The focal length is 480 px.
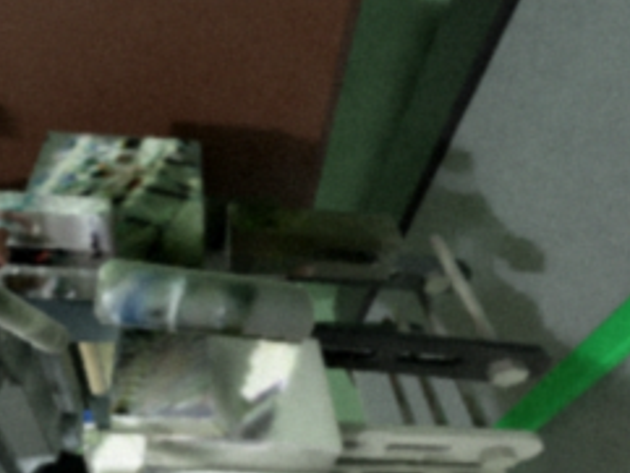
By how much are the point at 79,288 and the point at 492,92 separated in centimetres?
21.2

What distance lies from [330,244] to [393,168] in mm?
224

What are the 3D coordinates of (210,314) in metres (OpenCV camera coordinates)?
(-0.014, 0.010, 0.063)

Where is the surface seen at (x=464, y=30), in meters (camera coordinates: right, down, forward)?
(0.066, -0.099, 0.245)

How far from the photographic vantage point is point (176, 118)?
0.139m

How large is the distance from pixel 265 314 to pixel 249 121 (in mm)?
94

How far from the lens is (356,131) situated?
1.155 feet

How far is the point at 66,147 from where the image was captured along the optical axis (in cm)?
9.3

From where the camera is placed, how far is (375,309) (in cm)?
35.7

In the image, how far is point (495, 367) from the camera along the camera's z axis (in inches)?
4.97

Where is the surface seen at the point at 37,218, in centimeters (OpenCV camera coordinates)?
(-3.9, -0.2, 6.0)

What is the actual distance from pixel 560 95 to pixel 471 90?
55 millimetres

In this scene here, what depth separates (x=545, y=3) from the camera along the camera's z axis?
20.3cm

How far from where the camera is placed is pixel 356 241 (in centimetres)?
10.3

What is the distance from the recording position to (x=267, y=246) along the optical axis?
9.9cm

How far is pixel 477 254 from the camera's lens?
247 millimetres
